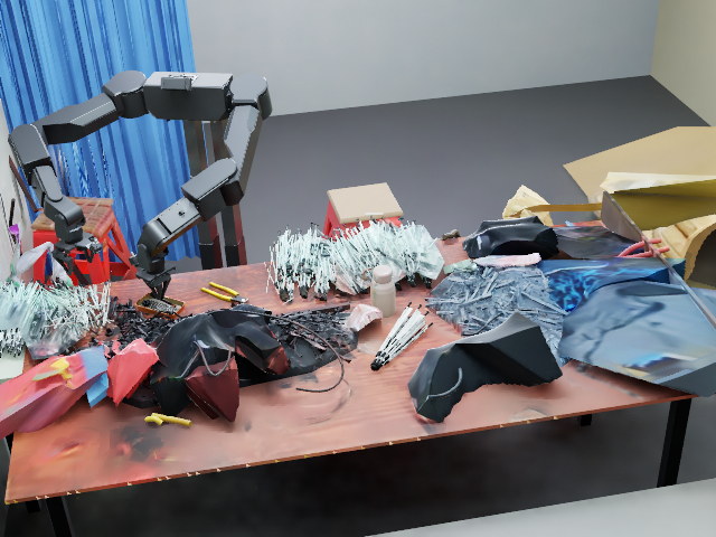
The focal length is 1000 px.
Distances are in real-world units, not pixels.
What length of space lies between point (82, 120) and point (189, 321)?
32.82 inches

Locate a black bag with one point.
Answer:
(511, 360)

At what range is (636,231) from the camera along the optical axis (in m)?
3.022

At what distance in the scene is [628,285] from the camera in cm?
278.6

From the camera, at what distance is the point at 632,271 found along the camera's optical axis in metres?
2.831

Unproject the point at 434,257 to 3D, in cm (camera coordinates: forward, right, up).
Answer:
(301.9, 23.2, 3.2)

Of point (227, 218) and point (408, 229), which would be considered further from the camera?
point (227, 218)

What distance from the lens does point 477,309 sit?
9.259 feet

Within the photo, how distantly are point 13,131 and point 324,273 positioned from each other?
102.7 cm

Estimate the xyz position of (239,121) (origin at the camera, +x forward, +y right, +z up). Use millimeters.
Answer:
(2989, -354, 441)

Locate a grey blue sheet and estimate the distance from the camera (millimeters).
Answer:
(684, 346), 2573 millimeters

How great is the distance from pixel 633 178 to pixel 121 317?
1920 millimetres

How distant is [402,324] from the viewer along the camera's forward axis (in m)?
2.800

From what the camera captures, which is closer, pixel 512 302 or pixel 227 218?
pixel 512 302

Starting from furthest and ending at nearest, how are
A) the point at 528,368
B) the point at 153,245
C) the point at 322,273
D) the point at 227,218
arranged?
the point at 227,218 > the point at 322,273 > the point at 153,245 > the point at 528,368

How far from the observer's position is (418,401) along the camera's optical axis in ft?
8.201

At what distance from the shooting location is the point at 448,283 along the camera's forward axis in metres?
2.943

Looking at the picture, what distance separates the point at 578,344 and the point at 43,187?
158.0cm

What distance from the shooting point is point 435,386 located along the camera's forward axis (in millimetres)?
2511
